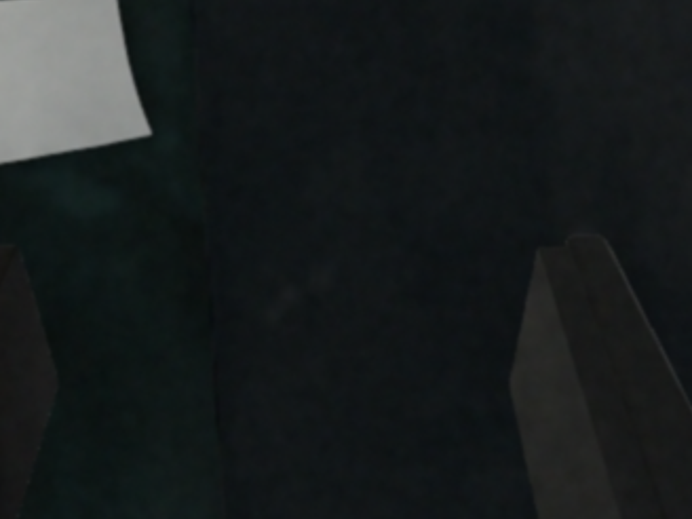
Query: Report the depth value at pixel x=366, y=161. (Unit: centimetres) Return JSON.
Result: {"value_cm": 16.5}
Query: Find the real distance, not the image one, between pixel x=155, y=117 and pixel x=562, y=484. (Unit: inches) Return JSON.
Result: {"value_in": 6.5}
